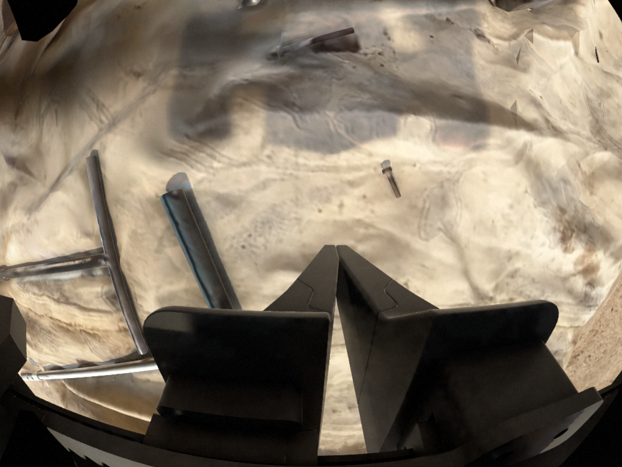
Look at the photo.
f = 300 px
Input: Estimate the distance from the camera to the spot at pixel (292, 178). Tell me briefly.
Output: It's about 166 millimeters away.
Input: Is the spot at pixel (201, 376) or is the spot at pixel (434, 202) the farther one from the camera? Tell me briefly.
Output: The spot at pixel (434, 202) is further.
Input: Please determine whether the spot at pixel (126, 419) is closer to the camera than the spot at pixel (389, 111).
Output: no
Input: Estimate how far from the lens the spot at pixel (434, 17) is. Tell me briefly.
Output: It's 151 millimeters away.
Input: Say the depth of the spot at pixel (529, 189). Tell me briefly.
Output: It's about 157 millimeters away.
